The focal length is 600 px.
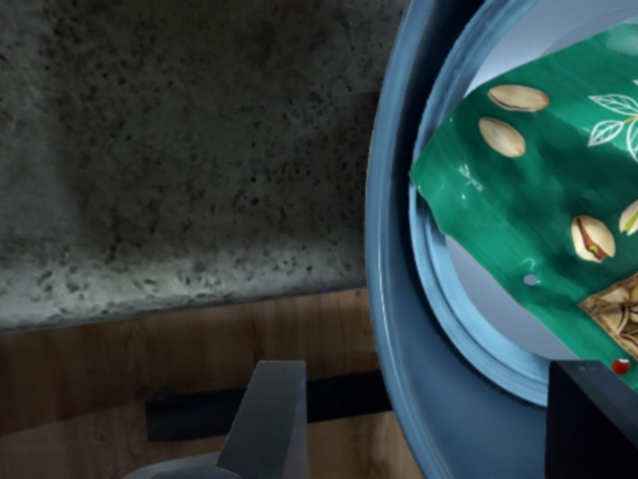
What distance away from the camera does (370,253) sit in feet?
0.499

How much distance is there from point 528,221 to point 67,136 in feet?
0.624

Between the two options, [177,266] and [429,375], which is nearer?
[429,375]

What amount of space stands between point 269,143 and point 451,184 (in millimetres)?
83

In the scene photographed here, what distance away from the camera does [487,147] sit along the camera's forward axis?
0.765 feet

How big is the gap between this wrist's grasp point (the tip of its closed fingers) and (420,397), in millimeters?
119

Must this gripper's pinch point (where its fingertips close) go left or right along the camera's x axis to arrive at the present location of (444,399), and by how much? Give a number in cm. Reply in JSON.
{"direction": "right", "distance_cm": 3.2}

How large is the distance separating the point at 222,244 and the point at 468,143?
0.115 meters

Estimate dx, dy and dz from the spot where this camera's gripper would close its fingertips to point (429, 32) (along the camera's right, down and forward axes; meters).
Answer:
(0.023, -0.105, 0.123)

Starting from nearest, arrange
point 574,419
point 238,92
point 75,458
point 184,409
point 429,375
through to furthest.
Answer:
point 574,419 → point 429,375 → point 238,92 → point 184,409 → point 75,458

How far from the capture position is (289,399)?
0.260 ft

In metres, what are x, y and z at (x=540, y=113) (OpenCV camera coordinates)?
(0.082, -0.046, 0.219)

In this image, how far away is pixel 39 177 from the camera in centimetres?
25.0

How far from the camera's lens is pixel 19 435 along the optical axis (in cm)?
111.0

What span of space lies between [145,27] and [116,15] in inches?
0.46

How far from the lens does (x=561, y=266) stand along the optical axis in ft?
0.794

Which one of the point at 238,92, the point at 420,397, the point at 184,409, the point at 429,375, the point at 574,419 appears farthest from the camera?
the point at 184,409

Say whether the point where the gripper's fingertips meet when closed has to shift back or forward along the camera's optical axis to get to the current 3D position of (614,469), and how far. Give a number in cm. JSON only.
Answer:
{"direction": "back", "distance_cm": 2.8}

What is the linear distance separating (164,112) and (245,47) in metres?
0.044

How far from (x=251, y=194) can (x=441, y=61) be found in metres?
0.100

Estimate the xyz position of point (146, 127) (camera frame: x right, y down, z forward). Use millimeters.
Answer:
(-72, -47, 257)

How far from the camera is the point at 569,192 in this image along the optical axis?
0.743 ft

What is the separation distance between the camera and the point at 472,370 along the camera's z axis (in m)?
0.268

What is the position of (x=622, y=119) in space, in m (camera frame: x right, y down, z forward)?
(0.108, -0.043, 0.209)

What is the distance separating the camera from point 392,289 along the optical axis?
0.229 m

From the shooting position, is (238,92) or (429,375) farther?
(238,92)

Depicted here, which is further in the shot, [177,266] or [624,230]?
[177,266]
